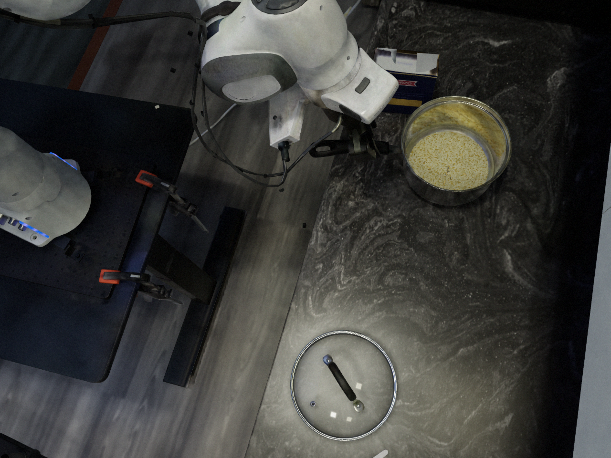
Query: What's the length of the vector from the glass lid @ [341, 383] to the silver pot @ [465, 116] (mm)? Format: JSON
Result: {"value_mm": 502}
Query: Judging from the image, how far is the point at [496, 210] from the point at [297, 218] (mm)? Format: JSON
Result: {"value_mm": 1037}
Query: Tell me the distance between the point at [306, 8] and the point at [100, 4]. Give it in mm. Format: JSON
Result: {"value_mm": 2161}
